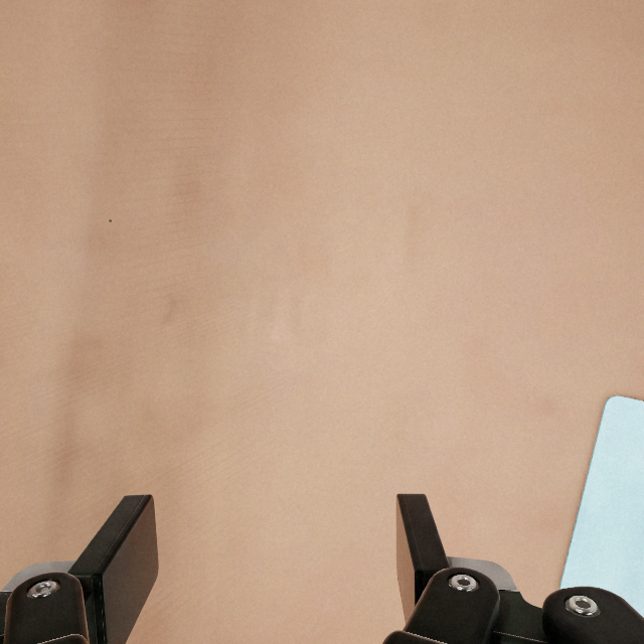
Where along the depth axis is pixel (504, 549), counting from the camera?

625 mm

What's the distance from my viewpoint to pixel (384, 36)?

580 mm

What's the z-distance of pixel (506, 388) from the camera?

613 mm

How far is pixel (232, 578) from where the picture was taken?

610 mm

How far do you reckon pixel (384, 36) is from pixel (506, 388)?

352 mm

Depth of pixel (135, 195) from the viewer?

577 mm

